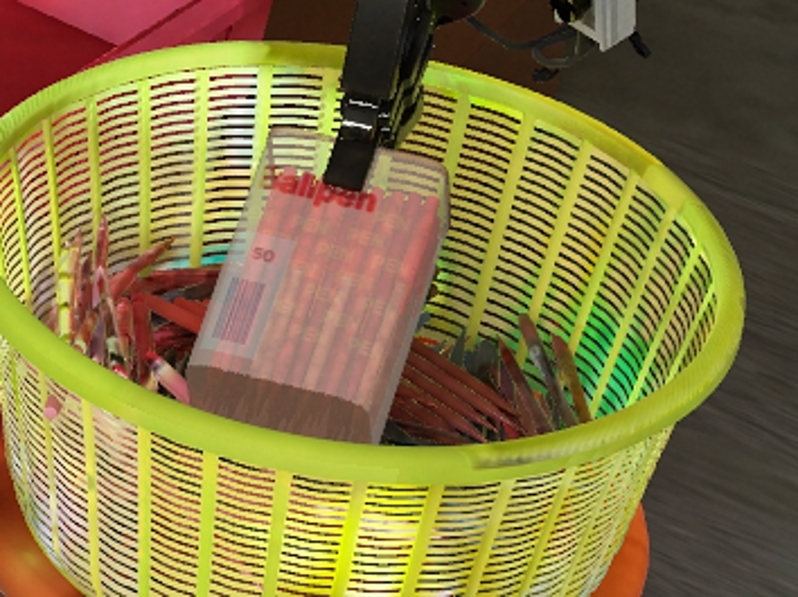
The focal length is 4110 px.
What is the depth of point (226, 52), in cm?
229.6
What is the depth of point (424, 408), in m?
2.215
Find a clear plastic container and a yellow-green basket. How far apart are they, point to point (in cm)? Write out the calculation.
Clear plastic container: at (300, 327), depth ≈ 205.3 cm
Yellow-green basket: at (84, 370), depth ≈ 200.6 cm
Difference across the image ≈ 11.0 cm
Depth difference = 205.3 - 200.6 = 4.7 cm
Total distance = √(difference across the image² + depth difference²) = √(11.0² + 4.7²) = 12.0 cm
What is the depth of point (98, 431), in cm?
209.9
